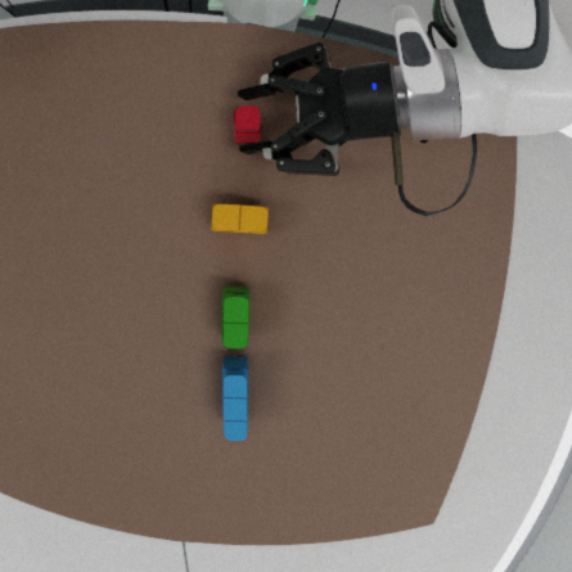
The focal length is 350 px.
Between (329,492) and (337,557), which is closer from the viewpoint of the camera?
(329,492)

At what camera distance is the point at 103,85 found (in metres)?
0.354

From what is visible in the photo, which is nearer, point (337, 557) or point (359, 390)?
point (359, 390)

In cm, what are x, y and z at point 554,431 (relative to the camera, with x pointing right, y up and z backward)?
(58.3, -34.8, -56.8)

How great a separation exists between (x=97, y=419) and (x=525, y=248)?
0.706 m

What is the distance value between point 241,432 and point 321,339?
15.6 cm

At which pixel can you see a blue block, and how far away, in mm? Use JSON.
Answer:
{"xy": [238, 411], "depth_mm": 387}

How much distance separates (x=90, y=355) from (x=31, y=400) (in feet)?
0.471

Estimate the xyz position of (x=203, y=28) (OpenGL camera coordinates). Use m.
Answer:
(-0.114, 0.331, -0.359)

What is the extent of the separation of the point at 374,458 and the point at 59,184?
1.941 ft

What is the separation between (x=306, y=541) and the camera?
504mm

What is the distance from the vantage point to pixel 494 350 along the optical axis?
0.497 metres

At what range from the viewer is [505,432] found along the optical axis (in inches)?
21.08

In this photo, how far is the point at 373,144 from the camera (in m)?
0.415

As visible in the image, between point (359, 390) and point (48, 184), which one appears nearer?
point (48, 184)

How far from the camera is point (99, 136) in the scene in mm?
365

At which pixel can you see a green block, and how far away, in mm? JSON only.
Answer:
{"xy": [230, 324], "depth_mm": 370}

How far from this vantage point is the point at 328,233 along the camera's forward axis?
1.393ft

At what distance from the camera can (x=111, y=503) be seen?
44.5 centimetres
